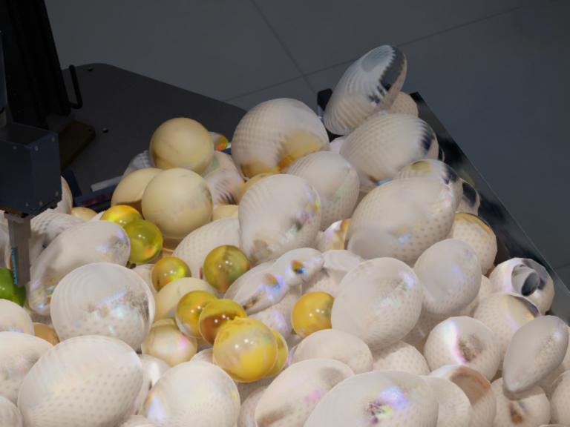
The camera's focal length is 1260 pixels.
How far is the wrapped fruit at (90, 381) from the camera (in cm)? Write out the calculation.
True span ~ 10.6 cm
Endpoints: (23, 381), (143, 381)
Apparent span = 143 - 23 = 120 px
Distance from the camera = focal length * true span / apparent span = 1260 * 10.6 / 120 = 111.3 cm
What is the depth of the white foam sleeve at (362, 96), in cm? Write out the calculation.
True span ~ 13.6 cm
Endpoints: (337, 134), (396, 46)
Apparent span = sqrt((396 - 337)**2 + (134 - 46)**2) = 106 px
Distance from the camera = focal length * true span / apparent span = 1260 * 13.6 / 106 = 161.7 cm
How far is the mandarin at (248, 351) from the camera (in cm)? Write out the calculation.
True span ~ 6.2 cm
Endpoints: (222, 327), (270, 370)
Apparent span = sqrt((270 - 222)**2 + (370 - 327)**2) = 64 px
Distance from the camera = focal length * true span / apparent span = 1260 * 6.2 / 64 = 122.1 cm
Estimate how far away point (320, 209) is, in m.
1.446
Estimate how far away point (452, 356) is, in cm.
128.4
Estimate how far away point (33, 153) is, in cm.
121.2
